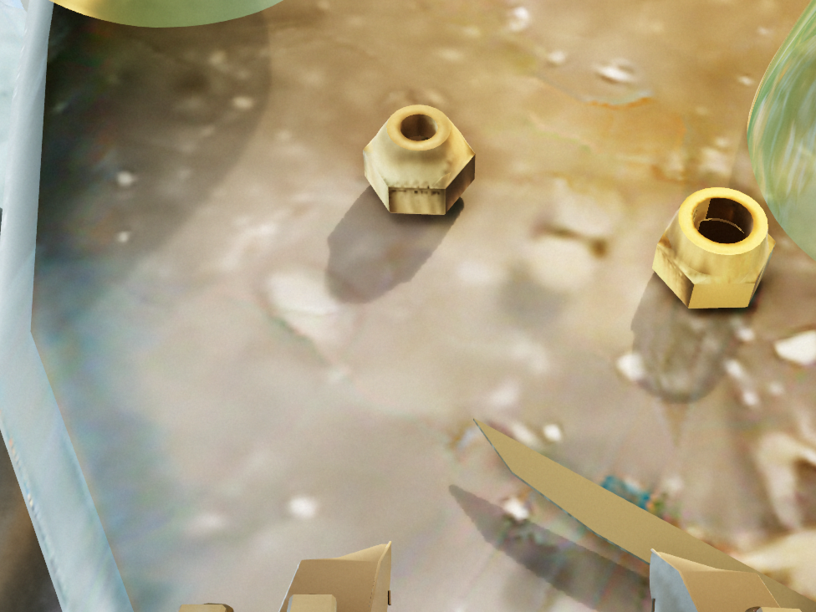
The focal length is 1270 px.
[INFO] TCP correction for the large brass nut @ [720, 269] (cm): 4.9 right and 4.6 up
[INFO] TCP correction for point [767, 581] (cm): 5.2 right and 1.4 down
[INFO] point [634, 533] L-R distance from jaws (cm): 2.5 right
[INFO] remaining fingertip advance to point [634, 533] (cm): 3.2
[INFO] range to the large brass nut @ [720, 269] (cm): 29.5
